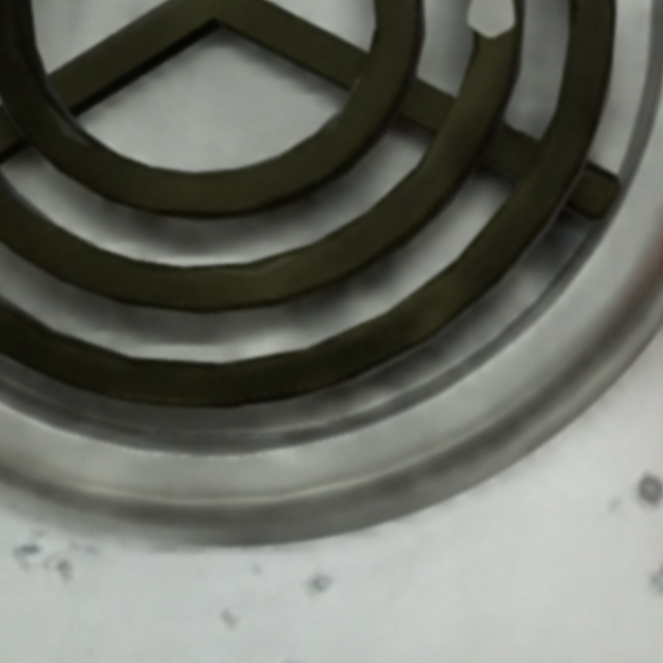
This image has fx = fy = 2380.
In this image, the depth of the spot at (396, 127) is roughly 0.297 metres.
The segment joining the spot at (312, 606) and the spot at (286, 355) has a length of 0.036 metres.
Measured point to point, the spot at (396, 127) and the spot at (236, 15) are 0.024 metres apart.
